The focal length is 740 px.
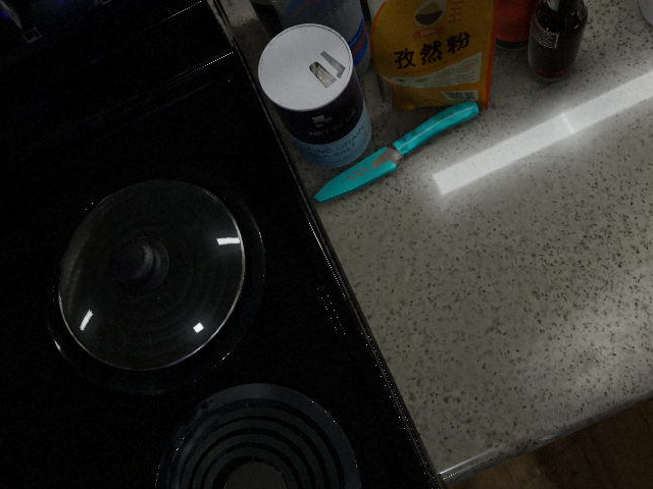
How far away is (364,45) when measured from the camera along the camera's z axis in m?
0.768

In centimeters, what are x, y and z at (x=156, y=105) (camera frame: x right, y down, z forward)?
(-17.9, -14.6, 78.0)

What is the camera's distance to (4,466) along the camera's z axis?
0.711 meters

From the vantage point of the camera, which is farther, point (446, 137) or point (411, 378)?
point (446, 137)

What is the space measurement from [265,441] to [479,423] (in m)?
0.196

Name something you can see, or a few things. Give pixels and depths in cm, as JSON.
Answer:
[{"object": "small dark bottle", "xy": [557, 22], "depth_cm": 67.3}, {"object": "glass lid", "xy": [132, 275], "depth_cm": 66.3}, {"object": "teal knife", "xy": [349, 182], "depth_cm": 76.5}]

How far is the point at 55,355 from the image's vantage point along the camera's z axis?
0.733 m

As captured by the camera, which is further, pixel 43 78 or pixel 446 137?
pixel 446 137

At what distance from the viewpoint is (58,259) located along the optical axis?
0.757 meters

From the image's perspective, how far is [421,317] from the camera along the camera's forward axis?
0.721 meters

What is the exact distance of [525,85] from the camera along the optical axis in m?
0.767

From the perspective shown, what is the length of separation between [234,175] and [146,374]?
21.3 cm

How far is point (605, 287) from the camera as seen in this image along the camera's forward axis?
0.695 m

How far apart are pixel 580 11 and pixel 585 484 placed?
106.1cm

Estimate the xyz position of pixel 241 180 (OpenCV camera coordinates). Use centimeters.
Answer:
(-8.6, -6.4, 74.6)

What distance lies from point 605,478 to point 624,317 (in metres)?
0.887

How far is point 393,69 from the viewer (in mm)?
704
